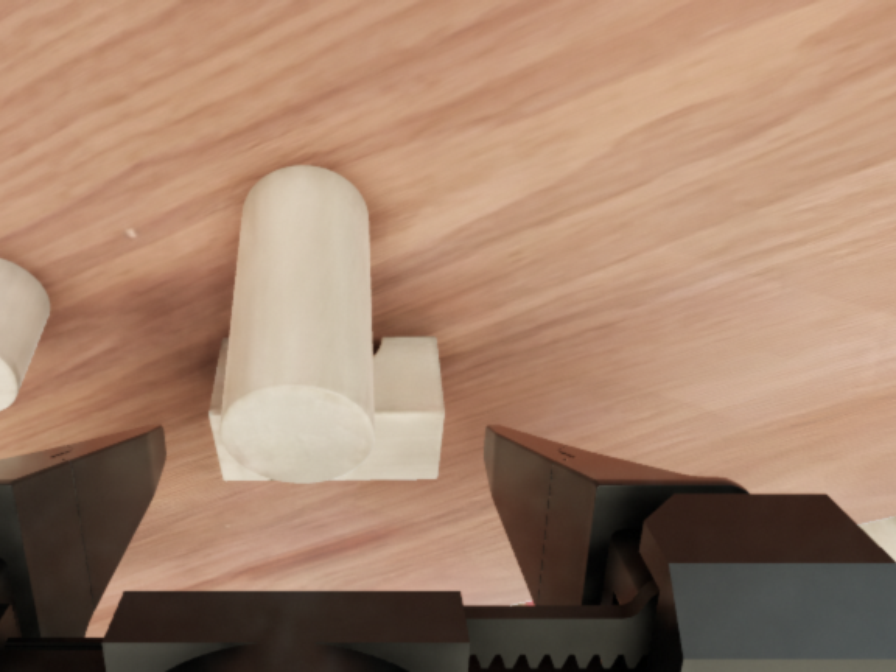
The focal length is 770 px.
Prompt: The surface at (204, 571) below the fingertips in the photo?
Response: Yes.

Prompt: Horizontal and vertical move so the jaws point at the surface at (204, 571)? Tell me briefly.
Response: About 5.3 centimetres left and 10.0 centimetres down.

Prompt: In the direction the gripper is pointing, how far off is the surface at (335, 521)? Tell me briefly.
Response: The surface at (335, 521): 5.7 centimetres.

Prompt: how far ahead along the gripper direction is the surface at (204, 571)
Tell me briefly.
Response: 7.0 centimetres or so.

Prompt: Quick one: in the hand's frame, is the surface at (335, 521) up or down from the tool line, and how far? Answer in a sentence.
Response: Go 6.6 centimetres down.

